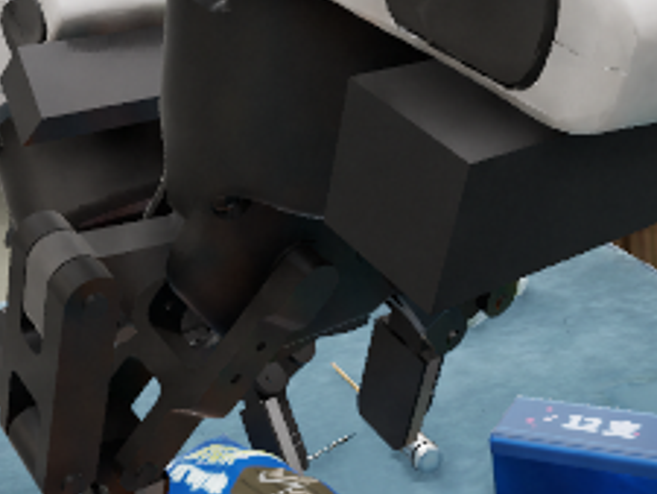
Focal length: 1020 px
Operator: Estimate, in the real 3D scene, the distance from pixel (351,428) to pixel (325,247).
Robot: 18.1 inches
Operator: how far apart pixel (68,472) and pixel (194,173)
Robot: 2.7 inches
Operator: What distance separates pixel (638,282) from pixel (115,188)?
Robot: 23.8 inches
